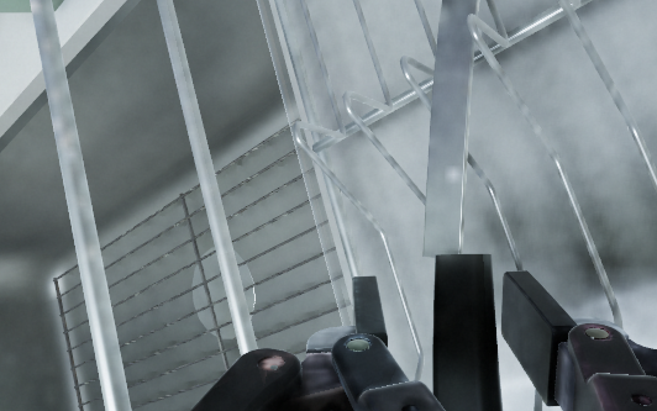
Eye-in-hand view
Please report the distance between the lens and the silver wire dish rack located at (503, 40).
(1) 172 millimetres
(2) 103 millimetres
1
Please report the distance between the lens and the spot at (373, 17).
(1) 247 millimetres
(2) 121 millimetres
1
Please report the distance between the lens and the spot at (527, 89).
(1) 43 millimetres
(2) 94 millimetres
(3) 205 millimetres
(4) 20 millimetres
3
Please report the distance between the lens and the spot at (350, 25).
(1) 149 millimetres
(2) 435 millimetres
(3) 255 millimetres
3
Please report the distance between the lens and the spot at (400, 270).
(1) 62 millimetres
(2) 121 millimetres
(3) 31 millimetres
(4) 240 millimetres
4
